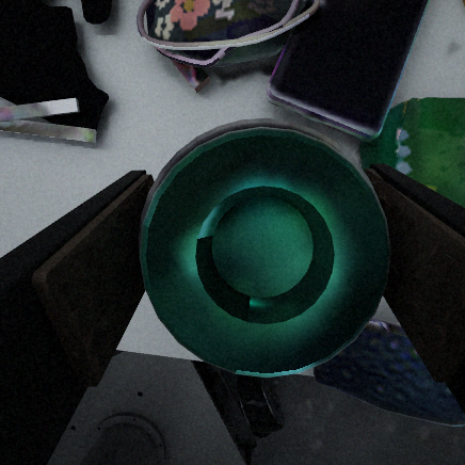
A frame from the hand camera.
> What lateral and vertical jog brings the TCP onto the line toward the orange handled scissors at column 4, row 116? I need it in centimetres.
left: 17.4 centimetres, up: 1.1 centimetres
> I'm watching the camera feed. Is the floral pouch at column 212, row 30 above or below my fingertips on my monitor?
above
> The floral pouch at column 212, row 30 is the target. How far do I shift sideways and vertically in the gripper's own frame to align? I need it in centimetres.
left: 2.7 centimetres, up: 6.2 centimetres
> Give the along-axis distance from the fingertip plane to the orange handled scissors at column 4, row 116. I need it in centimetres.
~13.0 centimetres
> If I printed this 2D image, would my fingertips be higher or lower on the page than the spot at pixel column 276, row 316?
higher
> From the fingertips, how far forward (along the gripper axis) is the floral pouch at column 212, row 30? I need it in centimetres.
~13.6 centimetres
